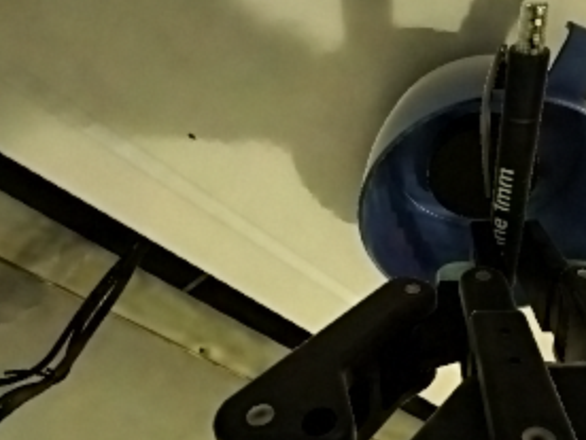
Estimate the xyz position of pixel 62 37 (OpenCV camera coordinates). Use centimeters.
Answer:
(-8.2, -7.1, 22.2)

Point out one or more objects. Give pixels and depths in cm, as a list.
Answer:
- black pen (527, 103): 11.4 cm

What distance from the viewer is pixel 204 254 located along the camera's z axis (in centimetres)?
28.4

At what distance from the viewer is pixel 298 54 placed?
0.661ft

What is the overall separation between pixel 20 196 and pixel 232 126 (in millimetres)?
211

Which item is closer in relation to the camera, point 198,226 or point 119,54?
point 119,54

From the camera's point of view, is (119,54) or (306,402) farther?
(119,54)

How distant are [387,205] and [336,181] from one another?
0.104 feet

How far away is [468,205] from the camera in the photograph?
20.9 cm

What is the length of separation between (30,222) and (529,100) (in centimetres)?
34.5

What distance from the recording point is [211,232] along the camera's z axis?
27.2 centimetres

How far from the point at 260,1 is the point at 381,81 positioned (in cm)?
5.4

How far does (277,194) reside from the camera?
0.250 metres

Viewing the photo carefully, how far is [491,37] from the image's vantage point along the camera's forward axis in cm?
17.6

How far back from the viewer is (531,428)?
65 mm

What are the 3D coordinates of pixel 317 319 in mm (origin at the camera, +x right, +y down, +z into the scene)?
(20, 61, 304)

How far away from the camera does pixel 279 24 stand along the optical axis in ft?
0.642
